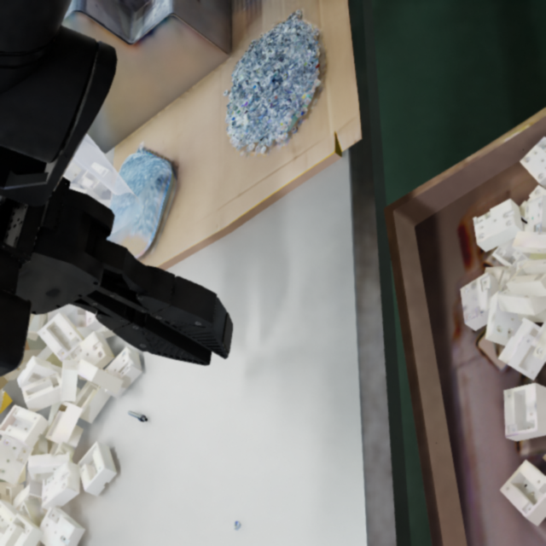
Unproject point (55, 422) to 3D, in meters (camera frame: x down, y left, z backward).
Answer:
(0.128, 0.186, -1.023)

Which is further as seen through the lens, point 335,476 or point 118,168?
point 118,168

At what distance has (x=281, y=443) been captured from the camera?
846 millimetres

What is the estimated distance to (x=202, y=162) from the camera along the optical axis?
42.71 inches

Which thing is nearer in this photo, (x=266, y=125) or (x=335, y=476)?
(x=335, y=476)

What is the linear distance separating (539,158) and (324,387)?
0.26m

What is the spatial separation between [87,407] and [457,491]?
338mm

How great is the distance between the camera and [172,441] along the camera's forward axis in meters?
0.94

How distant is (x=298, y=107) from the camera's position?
99.8 centimetres

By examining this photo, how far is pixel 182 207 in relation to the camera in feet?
3.52

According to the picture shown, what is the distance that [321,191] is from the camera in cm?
94.9

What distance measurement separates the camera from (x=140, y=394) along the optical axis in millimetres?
1002

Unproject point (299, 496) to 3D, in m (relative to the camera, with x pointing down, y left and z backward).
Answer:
(0.151, -0.018, -0.809)

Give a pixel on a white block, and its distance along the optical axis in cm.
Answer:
(527,244), 84.3 cm

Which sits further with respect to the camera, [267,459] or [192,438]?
[192,438]

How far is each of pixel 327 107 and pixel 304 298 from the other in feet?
0.57

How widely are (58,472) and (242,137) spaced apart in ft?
1.07

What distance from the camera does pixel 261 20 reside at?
1.13 meters
